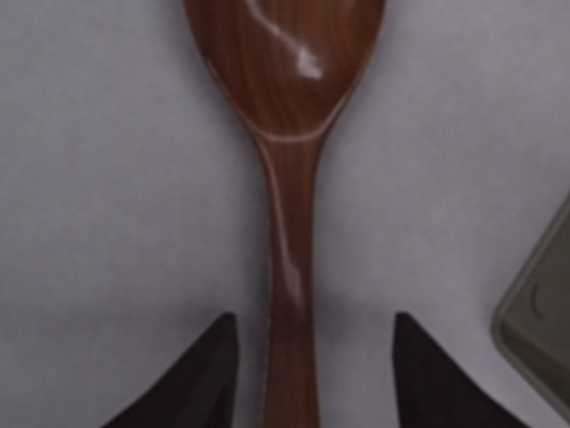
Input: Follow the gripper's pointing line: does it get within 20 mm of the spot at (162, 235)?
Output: No
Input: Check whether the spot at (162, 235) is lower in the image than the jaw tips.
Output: No
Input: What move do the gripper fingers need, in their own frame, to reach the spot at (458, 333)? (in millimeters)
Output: 41 mm right / 19 mm down / 17 mm forward
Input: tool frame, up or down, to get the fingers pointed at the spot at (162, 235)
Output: Up
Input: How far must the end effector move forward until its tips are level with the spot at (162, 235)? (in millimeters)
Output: Around 12 mm
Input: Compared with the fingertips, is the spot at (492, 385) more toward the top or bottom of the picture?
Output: Bottom
